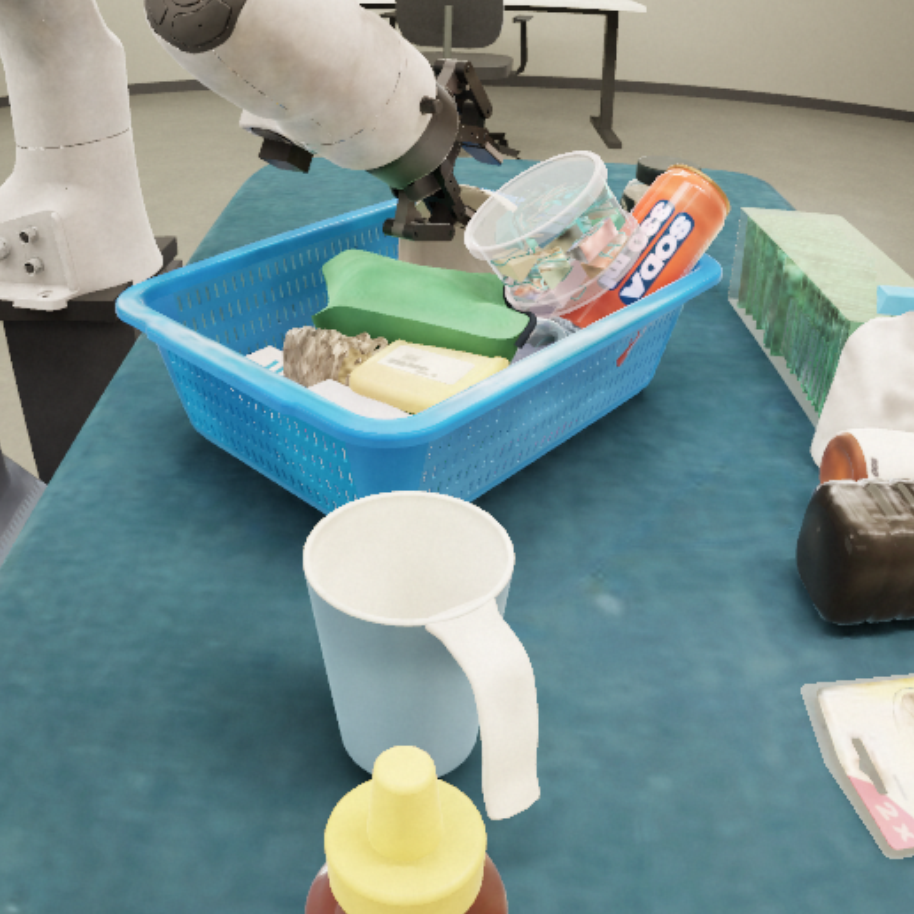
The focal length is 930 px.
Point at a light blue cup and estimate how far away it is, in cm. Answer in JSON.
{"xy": [441, 608], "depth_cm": 40.6}
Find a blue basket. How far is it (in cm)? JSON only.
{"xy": [503, 406], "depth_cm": 50.4}
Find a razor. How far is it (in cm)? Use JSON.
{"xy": [913, 773], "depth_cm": 36.5}
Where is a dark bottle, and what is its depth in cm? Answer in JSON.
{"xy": [858, 557], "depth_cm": 42.3}
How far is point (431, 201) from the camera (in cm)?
64.8
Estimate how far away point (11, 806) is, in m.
0.367
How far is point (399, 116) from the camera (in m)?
0.502
